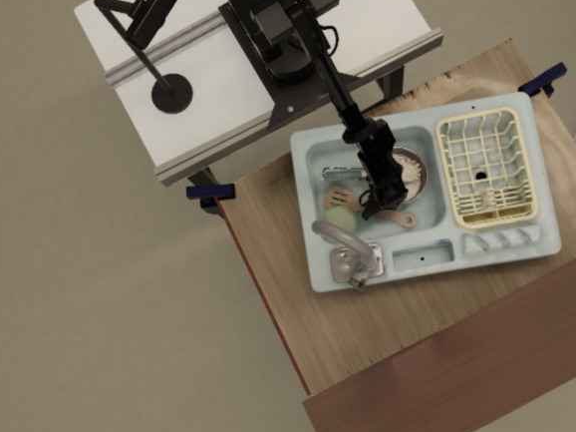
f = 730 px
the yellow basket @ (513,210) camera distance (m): 1.157
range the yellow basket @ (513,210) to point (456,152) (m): 0.136
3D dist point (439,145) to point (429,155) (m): 0.044
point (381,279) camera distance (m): 1.130
